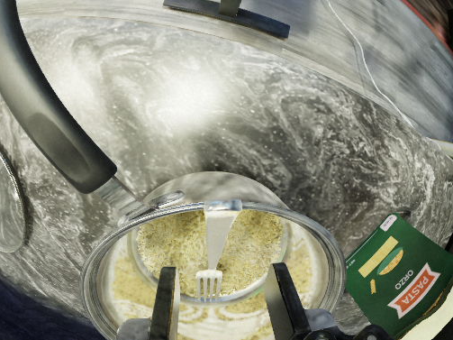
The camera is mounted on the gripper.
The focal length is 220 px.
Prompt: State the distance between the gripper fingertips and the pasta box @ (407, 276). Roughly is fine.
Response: It measures 8in.

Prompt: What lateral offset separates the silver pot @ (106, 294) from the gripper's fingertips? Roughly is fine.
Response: Close to 3in left.

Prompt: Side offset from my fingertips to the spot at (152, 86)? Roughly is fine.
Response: Estimate: 2in left.

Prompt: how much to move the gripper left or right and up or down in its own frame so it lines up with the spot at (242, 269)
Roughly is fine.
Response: The sideways and vertical offset from the gripper's axis to the spot at (242, 269) is 1in right and 4in down.

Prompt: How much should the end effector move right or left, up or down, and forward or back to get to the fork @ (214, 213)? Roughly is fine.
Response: Roughly 0in left, 1in up and 0in forward.

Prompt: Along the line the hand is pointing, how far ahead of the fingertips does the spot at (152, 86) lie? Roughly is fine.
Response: Close to 5in.

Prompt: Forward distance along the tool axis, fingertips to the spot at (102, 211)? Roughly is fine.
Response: About 4in.

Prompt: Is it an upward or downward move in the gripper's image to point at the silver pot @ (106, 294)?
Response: It has to go down to point at the silver pot @ (106, 294).

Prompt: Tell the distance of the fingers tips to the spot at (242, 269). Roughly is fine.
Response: Estimated at 5in.

